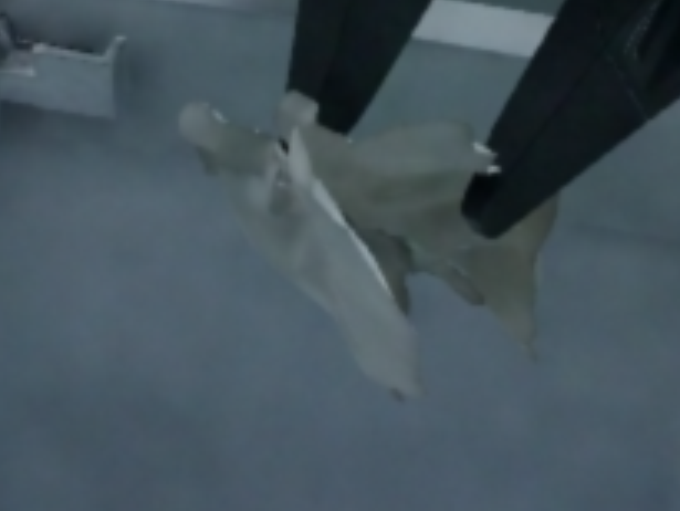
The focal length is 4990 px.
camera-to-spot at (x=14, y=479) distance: 1.03 meters
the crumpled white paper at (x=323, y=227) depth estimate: 0.82 meters
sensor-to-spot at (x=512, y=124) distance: 0.81 meters
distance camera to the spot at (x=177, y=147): 0.95 meters
